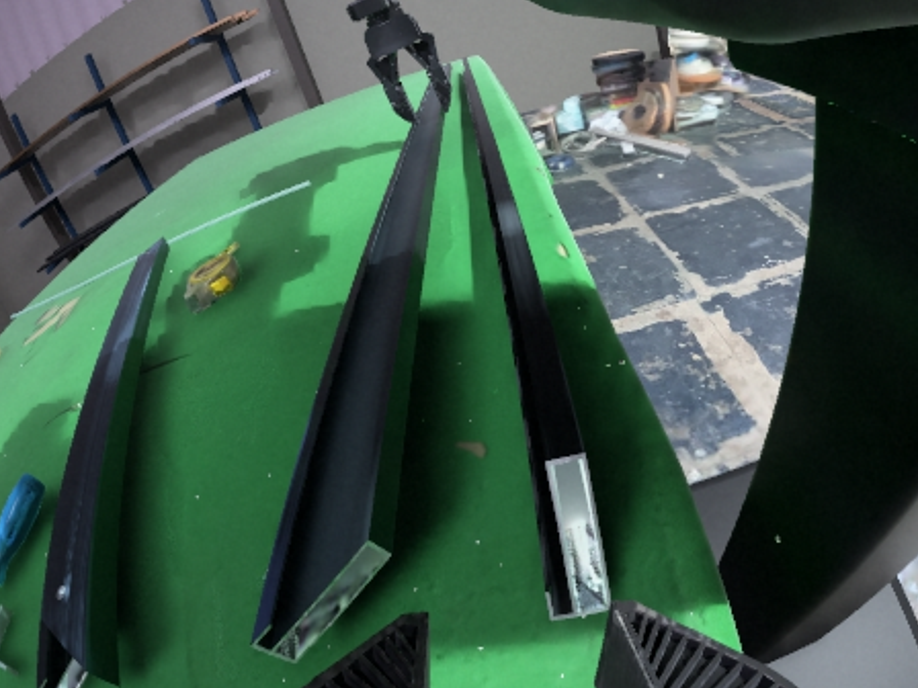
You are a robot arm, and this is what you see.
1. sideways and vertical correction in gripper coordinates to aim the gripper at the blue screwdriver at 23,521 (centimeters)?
The sideways and vertical offset from the gripper's axis to the blue screwdriver at 23,521 is 33.4 centimeters to the left and 10.4 centimeters down.
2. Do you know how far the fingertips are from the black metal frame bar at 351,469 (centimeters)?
The black metal frame bar at 351,469 is 12.2 centimeters away.
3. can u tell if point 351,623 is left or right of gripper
I'd say left.
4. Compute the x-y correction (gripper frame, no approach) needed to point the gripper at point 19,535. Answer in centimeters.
In the gripper's own frame, pointing the fingers straight at point 19,535 calls for a shift of 33.4 centimeters to the left and 11.2 centimeters down.
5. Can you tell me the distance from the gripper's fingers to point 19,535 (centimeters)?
Close to 37.7 centimeters.
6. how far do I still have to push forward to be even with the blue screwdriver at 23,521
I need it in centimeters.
14.3 centimeters more.
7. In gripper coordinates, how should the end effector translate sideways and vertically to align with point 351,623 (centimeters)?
The alignment correction needed for point 351,623 in gripper coordinates is 5.4 centimeters to the left and 6.6 centimeters down.
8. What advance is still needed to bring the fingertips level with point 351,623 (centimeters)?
7.6 centimeters along the approach axis.
